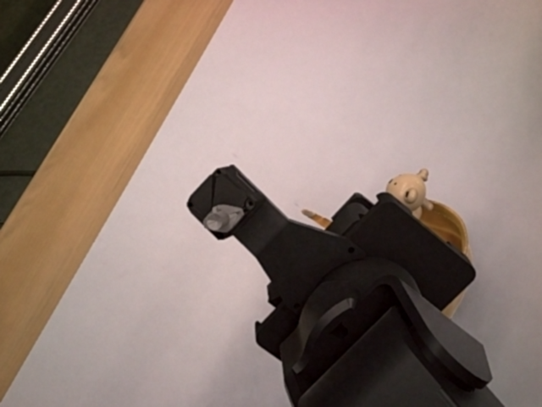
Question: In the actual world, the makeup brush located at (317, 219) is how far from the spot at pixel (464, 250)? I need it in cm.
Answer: Approx. 9.9 cm

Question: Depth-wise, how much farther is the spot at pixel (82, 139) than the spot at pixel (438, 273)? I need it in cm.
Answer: Approx. 34.8 cm

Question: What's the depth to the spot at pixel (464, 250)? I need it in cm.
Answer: Approx. 55.1 cm

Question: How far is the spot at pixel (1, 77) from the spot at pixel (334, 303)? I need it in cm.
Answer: Approx. 142.0 cm

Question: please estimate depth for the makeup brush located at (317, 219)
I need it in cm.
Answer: Approx. 53.8 cm

